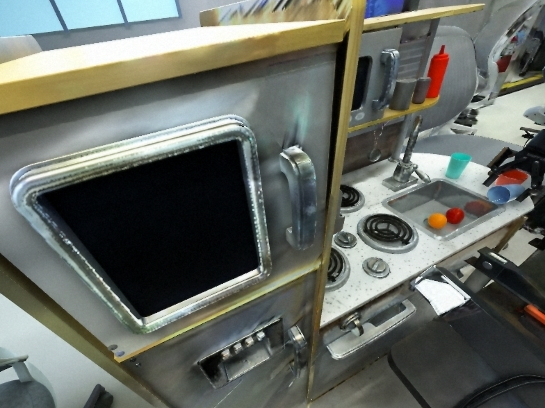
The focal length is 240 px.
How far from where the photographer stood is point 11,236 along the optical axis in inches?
5.27

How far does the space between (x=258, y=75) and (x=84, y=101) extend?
10.4cm

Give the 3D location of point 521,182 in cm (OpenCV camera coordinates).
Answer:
(65.8, -5.6, 69.1)

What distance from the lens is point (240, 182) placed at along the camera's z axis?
192 millimetres

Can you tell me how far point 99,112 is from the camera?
0.414ft

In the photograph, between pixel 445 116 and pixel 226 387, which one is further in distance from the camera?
pixel 445 116

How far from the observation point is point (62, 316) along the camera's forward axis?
0.178 meters

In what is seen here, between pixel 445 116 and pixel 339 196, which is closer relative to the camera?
pixel 339 196

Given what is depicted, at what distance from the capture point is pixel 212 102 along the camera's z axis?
0.501 feet

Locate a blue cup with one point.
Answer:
[495,196]

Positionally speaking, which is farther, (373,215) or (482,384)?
(373,215)

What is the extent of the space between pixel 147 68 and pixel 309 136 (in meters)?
0.127

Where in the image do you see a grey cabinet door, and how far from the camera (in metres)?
(242, 375), 0.408 metres

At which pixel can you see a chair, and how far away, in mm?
(491, 35), 1759 mm

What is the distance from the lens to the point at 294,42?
0.155 m

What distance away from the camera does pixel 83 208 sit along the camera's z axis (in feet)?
0.475

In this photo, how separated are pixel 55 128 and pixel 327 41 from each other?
175mm

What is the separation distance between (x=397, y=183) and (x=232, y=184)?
688mm

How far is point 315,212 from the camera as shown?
0.208 metres

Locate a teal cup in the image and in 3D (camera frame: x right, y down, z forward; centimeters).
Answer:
[454, 165], at (53.5, -11.2, 75.1)

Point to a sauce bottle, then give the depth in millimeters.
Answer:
[434,72], 598 millimeters

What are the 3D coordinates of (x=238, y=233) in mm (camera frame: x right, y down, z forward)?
(-33, 28, 219)
